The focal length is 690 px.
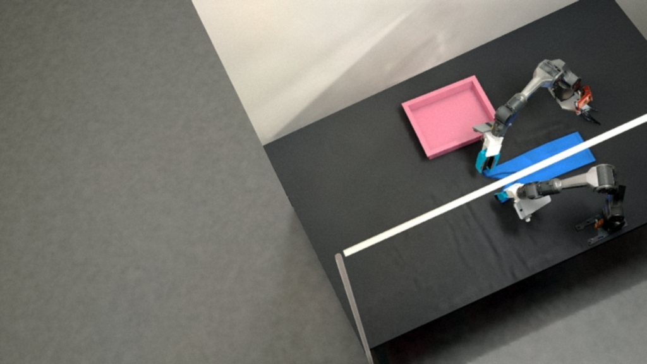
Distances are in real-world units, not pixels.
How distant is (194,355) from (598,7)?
8.691 feet

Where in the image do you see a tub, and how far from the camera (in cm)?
(449, 115), 314.8 cm

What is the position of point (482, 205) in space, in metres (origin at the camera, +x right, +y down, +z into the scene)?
(0.676, 0.101, 2.938)

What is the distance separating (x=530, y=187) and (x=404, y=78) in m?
0.937

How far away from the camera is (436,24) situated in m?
3.012

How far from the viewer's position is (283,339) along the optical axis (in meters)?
3.559

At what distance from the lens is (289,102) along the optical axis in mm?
3045

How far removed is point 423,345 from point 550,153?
1146mm

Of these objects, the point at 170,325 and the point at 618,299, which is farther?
the point at 170,325

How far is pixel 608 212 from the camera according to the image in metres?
2.689

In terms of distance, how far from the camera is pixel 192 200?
399.7 centimetres

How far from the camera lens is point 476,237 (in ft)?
9.453

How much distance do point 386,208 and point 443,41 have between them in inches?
32.07

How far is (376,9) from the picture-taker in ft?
9.054

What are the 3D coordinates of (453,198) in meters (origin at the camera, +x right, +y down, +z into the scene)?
(0.559, 0.069, 2.974)

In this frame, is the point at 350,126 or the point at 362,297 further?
the point at 350,126

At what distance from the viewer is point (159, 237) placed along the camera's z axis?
12.883 ft

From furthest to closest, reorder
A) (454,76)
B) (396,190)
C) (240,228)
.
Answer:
(240,228)
(454,76)
(396,190)
